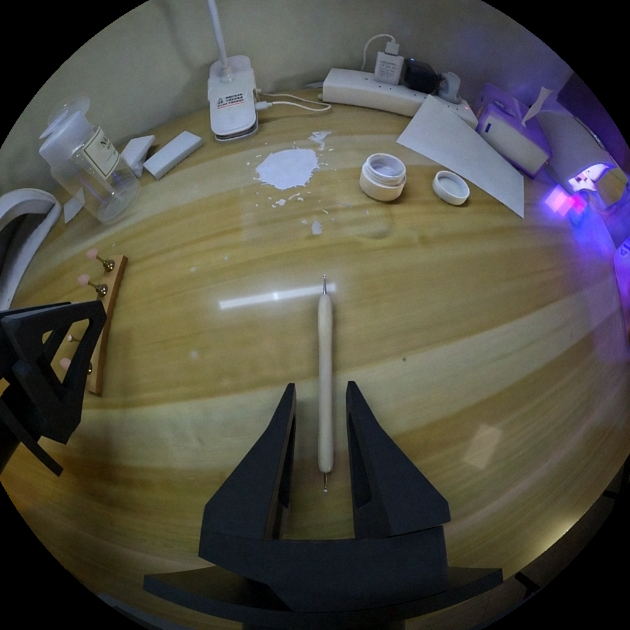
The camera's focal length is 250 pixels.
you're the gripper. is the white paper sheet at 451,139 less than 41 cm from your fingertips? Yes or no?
yes

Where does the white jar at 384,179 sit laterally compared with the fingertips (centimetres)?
right by 4.6 cm

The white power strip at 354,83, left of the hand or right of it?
right

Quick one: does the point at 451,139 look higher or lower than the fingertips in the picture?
higher

